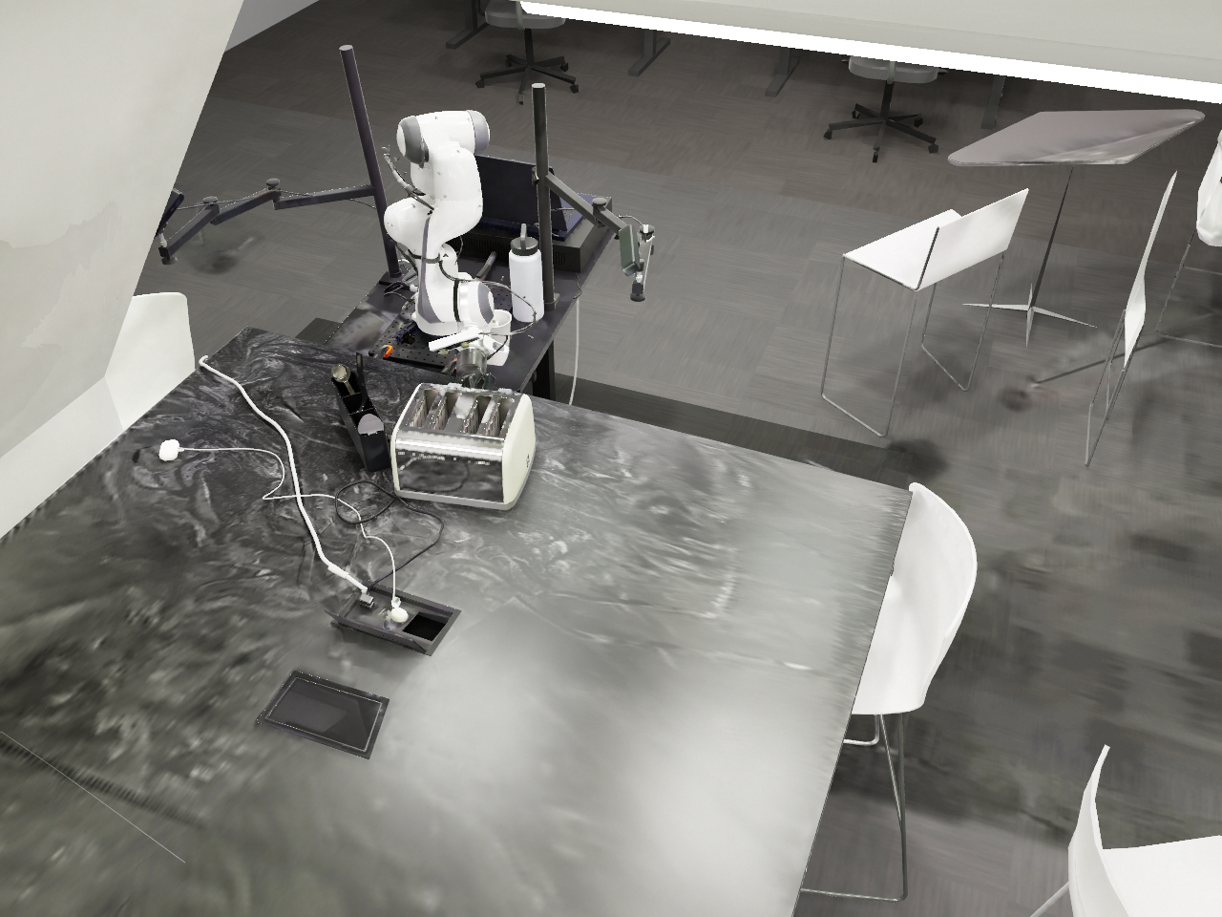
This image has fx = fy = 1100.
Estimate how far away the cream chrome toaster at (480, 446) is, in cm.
254.6
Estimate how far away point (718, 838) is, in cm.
184.6
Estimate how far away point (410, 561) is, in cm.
229.1
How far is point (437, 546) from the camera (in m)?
2.371
